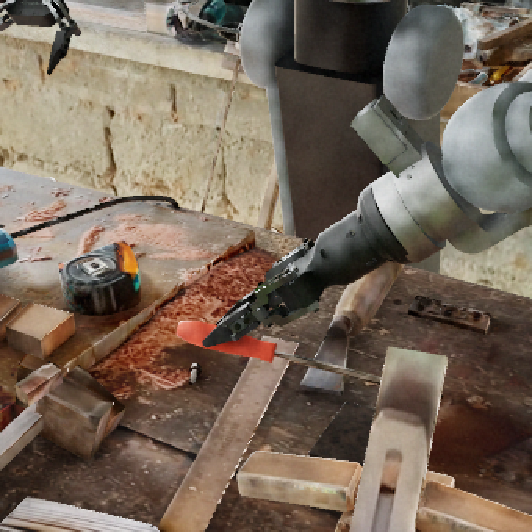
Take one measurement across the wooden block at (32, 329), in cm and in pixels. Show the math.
Physical span ~ 6.3 cm
Opposite edges: (8, 323), (70, 339)
Span in pixels = sqrt((70 - 8)**2 + (339 - 323)**2) = 64 px
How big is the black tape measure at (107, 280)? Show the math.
Physical span ~ 8.4 cm
Opposite edges: (62, 295), (138, 270)
Span in pixels = sqrt((138 - 62)**2 + (295 - 270)**2) = 80 px
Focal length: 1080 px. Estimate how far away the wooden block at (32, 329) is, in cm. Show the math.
Depth = focal length * physical span / span in pixels = 1080 * 6.3 / 64 = 106.3 cm
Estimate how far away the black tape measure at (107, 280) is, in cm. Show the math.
Depth = focal length * physical span / span in pixels = 1080 * 8.4 / 80 = 113.4 cm
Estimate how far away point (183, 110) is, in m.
2.688
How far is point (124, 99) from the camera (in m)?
2.782
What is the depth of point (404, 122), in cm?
84.2
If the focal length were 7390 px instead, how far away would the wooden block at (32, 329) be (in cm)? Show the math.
Depth = focal length * physical span / span in pixels = 7390 * 6.3 / 64 = 727.5 cm
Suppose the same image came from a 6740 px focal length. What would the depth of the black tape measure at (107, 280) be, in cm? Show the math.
Depth = focal length * physical span / span in pixels = 6740 * 8.4 / 80 = 707.7 cm
